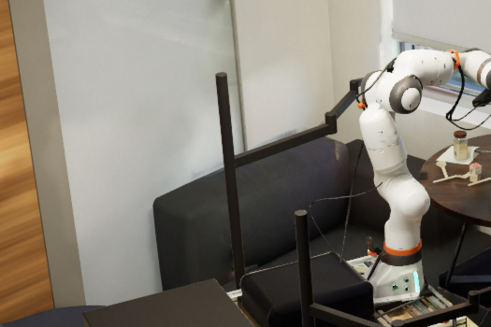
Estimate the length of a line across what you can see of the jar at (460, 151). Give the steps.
Real span ≈ 8.7 cm
Edge pixels: (460, 138), (460, 161)
Span in pixels = 161 - 138 = 23 px
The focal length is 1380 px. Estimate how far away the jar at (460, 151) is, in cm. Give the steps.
Depth = focal length · real span / span in pixels = 1380 · 8.7 / 23 = 522.0 cm
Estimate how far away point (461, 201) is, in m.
4.658
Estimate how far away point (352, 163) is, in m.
6.052
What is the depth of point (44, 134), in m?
5.201
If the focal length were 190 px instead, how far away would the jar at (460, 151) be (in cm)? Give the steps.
Depth = focal length · real span / span in pixels = 190 · 8.7 / 23 = 71.9 cm
